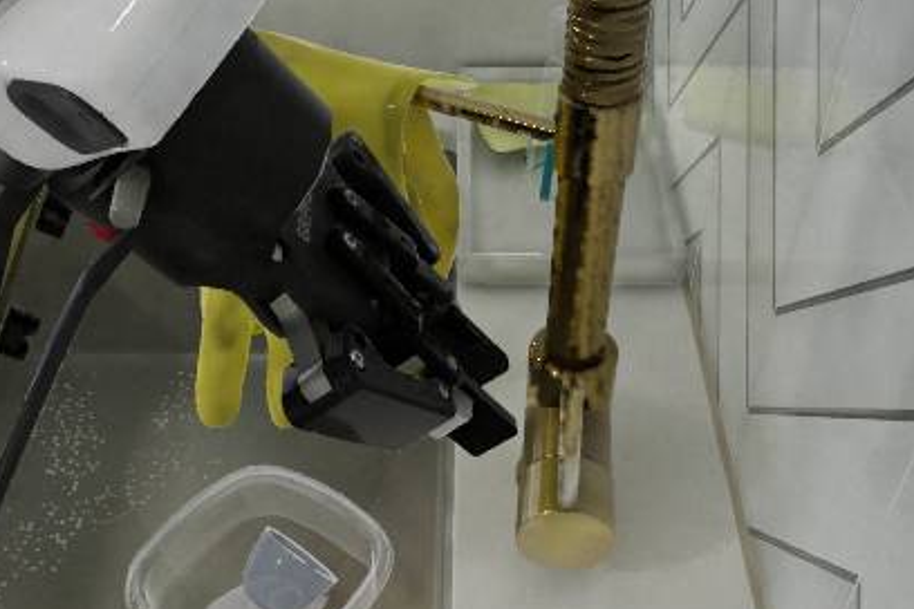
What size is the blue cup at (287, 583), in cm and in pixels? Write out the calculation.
Physical span ≈ 5.7 cm
Endpoints: (251, 554), (313, 604)
Span in the image = sqrt((313 - 251)^2 + (604 - 554)^2) = 80 px
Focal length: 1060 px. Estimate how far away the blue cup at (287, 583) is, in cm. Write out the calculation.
Depth = focal length * physical span / span in the image = 1060 * 5.7 / 80 = 75.5 cm
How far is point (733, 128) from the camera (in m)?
0.559
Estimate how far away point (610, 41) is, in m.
0.368
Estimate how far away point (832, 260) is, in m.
0.407
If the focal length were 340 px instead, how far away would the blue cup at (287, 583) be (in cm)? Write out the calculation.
Depth = focal length * physical span / span in the image = 340 * 5.7 / 80 = 24.2 cm
